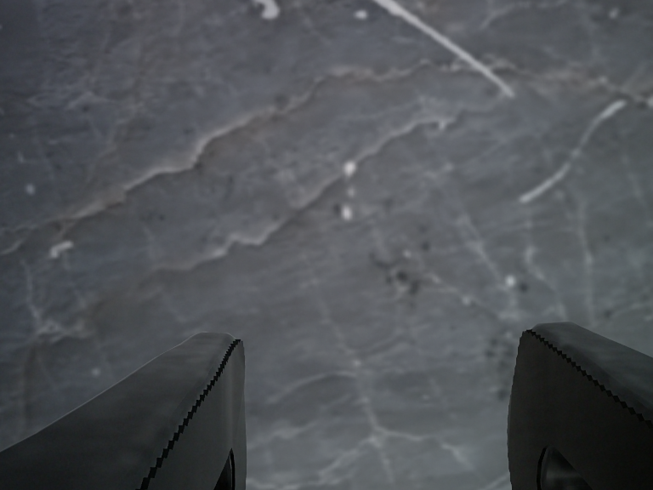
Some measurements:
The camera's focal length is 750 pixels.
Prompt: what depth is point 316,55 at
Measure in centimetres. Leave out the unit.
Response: 16.5

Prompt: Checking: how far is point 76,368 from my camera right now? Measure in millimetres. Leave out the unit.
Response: 153

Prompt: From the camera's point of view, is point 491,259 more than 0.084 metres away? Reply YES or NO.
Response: YES

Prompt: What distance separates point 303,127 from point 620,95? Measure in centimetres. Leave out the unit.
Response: 7.0

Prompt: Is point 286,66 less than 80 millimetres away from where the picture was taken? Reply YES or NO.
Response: NO

